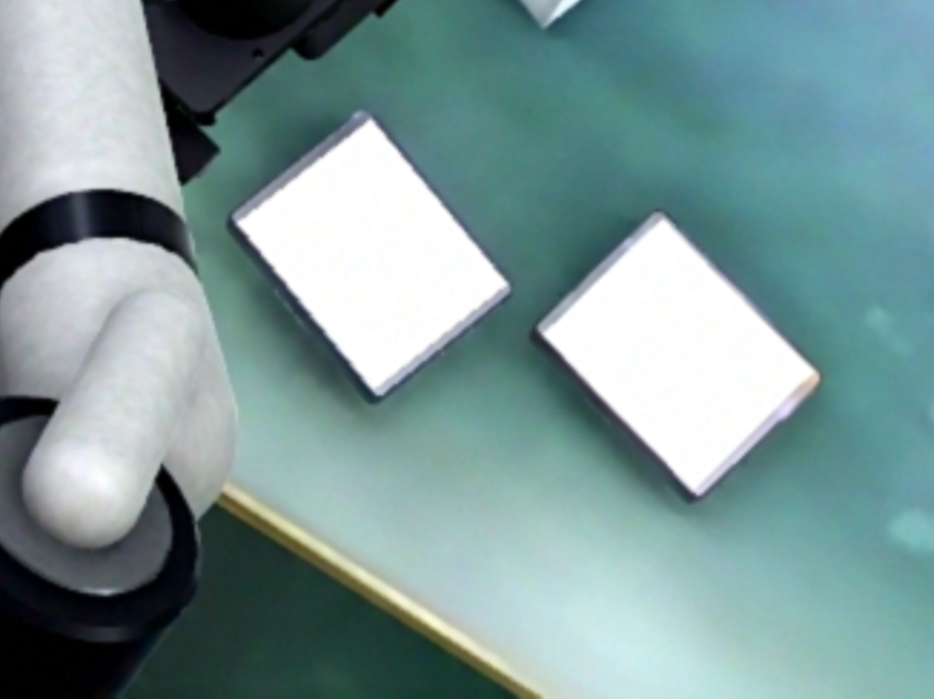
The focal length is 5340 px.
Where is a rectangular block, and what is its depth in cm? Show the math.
Pixel: (703, 405)
Edges: (600, 278), (753, 431)
Apparent size = √((753 − 600)² + (431 − 278)²) = 216 px
Real size ≈ 8.3 cm
Depth = focal length × real size / apparent size = 5340 × 8.3 / 216 = 205.2 cm
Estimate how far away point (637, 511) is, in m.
2.077
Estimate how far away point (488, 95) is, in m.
2.105
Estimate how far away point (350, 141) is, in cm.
205.9
